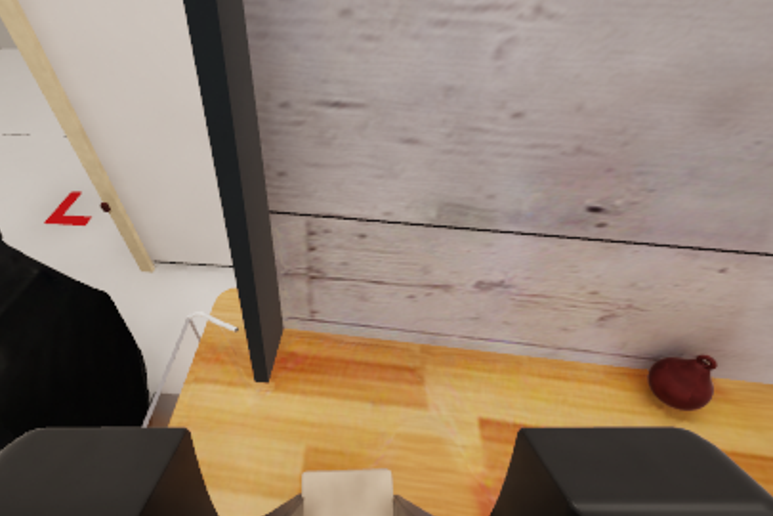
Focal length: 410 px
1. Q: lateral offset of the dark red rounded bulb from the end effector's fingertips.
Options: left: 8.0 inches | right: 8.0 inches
right: 8.0 inches
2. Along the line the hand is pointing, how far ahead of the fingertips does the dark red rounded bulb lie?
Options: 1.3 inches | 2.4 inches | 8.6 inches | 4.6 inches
4.6 inches
